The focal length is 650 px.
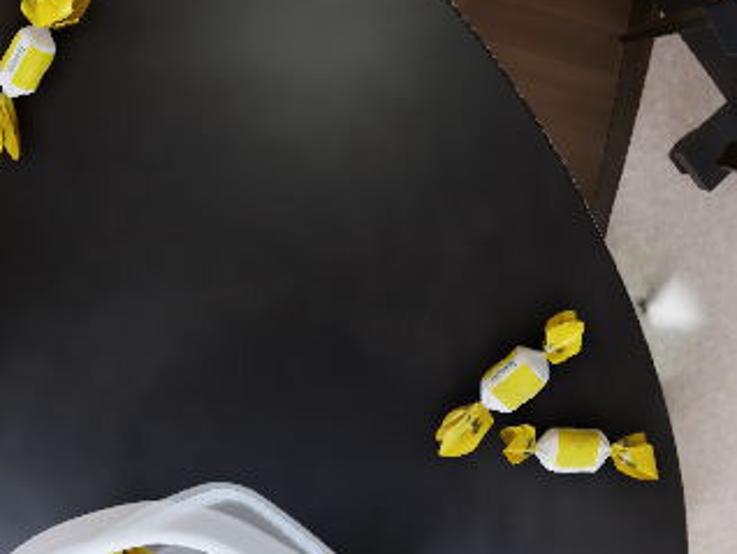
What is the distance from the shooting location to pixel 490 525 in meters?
0.234

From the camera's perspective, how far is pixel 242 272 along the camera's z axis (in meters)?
0.211

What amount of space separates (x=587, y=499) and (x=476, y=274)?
10.2 centimetres

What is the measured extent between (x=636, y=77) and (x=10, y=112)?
34.97 inches

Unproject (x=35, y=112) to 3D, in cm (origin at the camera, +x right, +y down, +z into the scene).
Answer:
(-11.7, -5.5, 20.1)

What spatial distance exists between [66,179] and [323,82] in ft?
0.316

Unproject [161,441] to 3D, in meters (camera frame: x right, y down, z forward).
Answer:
(-0.079, 0.063, 0.233)

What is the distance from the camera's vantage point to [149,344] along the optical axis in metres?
0.221

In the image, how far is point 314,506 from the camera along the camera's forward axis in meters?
0.236

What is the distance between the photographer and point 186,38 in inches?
7.52

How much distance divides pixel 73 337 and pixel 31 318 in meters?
0.019

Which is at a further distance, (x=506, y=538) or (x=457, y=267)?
(x=506, y=538)

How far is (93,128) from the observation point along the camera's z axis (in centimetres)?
20.1

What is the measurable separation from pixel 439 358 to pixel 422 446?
0.115 ft

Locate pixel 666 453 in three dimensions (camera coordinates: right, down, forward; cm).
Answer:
(11.1, 6.9, 22.1)

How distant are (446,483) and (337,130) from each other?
0.430 feet

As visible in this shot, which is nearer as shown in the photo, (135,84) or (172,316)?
(135,84)

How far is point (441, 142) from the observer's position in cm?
19.5

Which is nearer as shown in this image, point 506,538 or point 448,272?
point 448,272

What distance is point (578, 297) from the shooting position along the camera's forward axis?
8.11 inches

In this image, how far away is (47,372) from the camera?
0.750 ft
